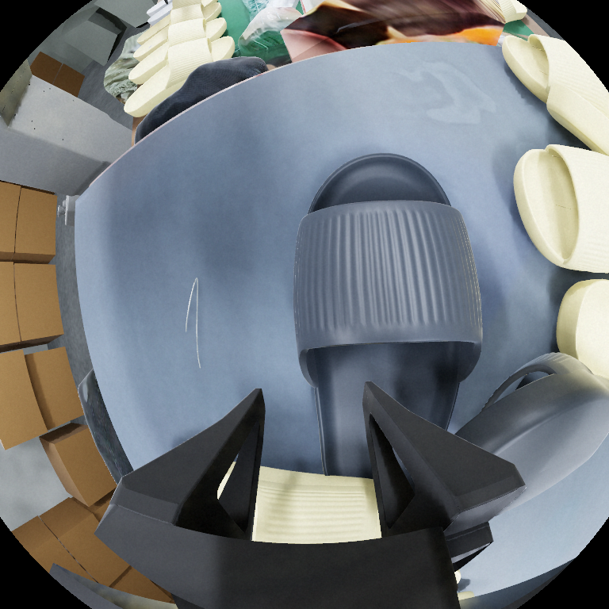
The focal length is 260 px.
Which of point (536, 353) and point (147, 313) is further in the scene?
point (147, 313)

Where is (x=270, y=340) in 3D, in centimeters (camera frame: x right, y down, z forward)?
(-2.7, 2.9, 20.0)

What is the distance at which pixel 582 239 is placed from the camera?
0.099 meters

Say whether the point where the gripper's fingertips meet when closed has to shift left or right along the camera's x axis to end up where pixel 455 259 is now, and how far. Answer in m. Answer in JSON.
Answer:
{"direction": "right", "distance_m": 0.070}

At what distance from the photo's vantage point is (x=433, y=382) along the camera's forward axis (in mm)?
149

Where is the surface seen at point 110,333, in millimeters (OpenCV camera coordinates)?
(-233, 35, 245)

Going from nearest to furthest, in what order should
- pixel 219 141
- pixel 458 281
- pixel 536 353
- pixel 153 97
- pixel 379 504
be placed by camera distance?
1. pixel 379 504
2. pixel 458 281
3. pixel 536 353
4. pixel 219 141
5. pixel 153 97

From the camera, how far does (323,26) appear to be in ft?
0.512

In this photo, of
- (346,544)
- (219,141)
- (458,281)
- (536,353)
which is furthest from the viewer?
(219,141)

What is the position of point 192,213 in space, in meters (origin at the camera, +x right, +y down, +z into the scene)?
(-0.103, -0.083, 0.209)

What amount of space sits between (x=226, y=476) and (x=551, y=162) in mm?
388

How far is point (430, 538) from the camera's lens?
2.7 centimetres

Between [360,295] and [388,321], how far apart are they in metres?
0.017

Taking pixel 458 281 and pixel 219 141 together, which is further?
pixel 219 141

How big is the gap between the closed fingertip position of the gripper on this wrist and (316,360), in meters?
0.048

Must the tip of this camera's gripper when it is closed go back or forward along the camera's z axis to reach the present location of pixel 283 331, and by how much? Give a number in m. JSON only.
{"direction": "forward", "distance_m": 0.087}

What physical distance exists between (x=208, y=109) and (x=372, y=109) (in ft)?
0.546

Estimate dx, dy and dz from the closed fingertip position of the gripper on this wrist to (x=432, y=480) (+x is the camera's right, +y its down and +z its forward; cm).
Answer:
(2.4, -0.4, -7.0)

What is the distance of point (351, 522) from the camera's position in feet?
0.368

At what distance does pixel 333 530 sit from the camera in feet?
0.360

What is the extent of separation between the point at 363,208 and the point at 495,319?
138 mm

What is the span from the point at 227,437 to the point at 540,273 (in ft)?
0.798

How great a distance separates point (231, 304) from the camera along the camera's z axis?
205mm

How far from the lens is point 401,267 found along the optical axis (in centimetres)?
10.8

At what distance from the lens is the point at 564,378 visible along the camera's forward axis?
74 mm

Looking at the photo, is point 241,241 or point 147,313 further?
point 147,313

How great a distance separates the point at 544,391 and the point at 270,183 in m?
0.227
